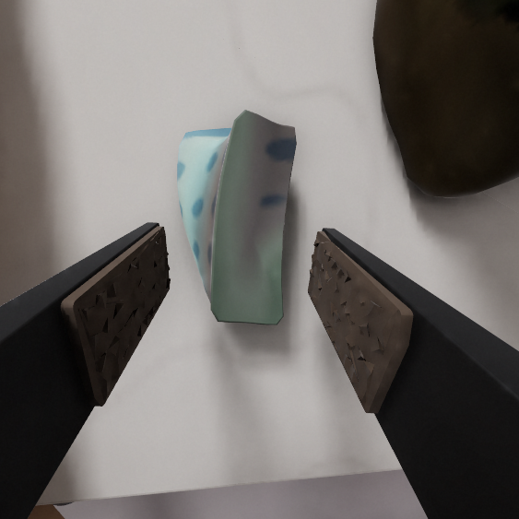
Tell me the distance from the viewpoint to the small curved block.
A) 3.5 inches
B) 2.1 inches

A)

Report the longest visible dimension of the small curved block.
A) 2.0 inches
B) 3.1 inches
C) 4.8 inches

B)

